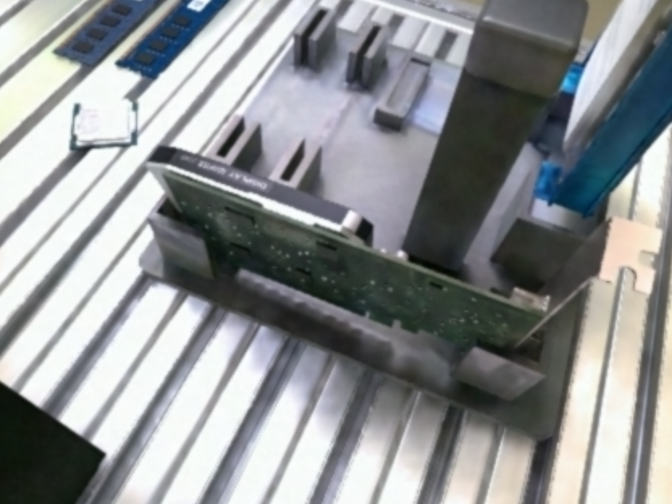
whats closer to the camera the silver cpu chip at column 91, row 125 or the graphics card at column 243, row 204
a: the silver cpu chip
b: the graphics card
b: the graphics card
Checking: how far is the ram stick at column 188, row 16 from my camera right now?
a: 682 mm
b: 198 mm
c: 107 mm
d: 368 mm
d: 368 mm
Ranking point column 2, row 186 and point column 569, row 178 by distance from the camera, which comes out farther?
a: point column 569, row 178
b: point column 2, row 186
b: point column 2, row 186
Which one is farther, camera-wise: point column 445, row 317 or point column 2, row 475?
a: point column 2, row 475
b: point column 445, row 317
b: point column 445, row 317
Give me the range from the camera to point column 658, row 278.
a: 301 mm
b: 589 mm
a: 301 mm
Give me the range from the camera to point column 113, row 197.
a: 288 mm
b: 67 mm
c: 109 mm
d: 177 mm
a: 288 mm
